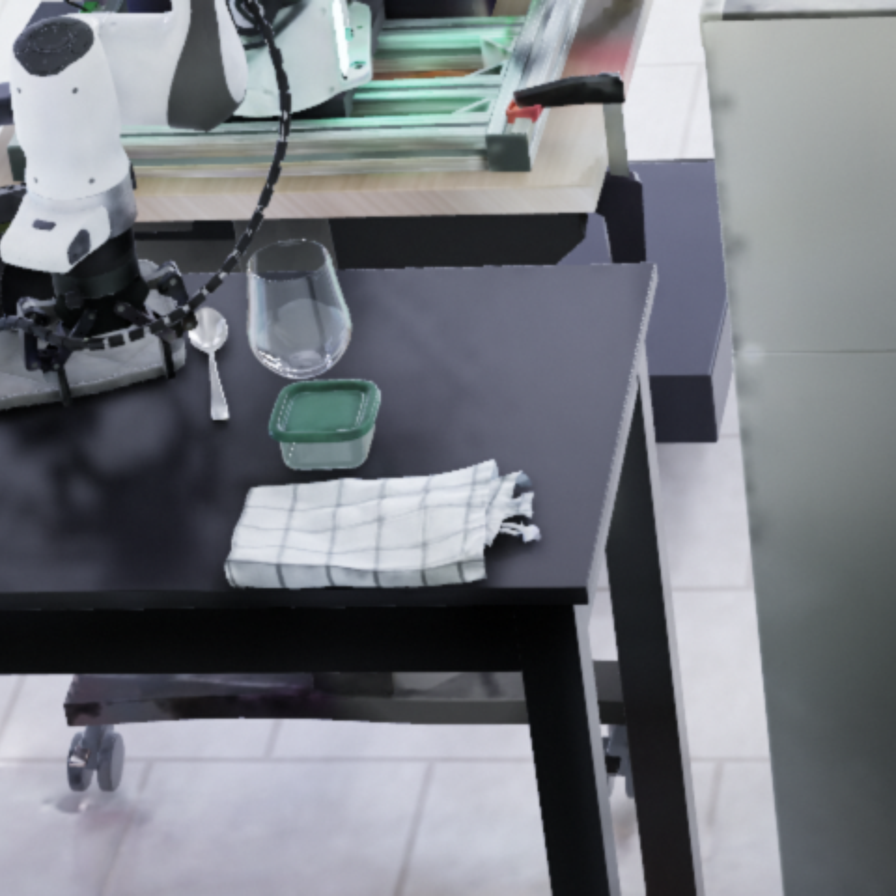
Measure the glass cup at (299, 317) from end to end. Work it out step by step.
Real size ≈ 12.2 cm
Edges: (299, 238), (299, 378)
Size in the image = 378 - 238 = 140 px
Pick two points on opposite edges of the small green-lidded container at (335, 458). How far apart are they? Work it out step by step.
Real size ≈ 7.2 cm
Edges: (285, 461), (369, 444)
Size in the image = √((369 - 285)² + (461 - 444)²) = 86 px
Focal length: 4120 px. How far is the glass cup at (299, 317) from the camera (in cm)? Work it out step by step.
Distance = focal length × real size / size in the image = 4120 × 12.2 / 140 = 359.0 cm
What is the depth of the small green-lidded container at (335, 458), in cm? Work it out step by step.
Distance = focal length × real size / size in the image = 4120 × 7.2 / 86 = 344.9 cm
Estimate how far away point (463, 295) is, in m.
3.678
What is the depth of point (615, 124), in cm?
388.9
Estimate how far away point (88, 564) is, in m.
3.383
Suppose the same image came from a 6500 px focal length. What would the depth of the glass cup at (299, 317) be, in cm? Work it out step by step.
Distance = focal length × real size / size in the image = 6500 × 12.2 / 140 = 566.4 cm
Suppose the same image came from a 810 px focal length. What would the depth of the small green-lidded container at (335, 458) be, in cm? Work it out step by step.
Distance = focal length × real size / size in the image = 810 × 7.2 / 86 = 67.8 cm
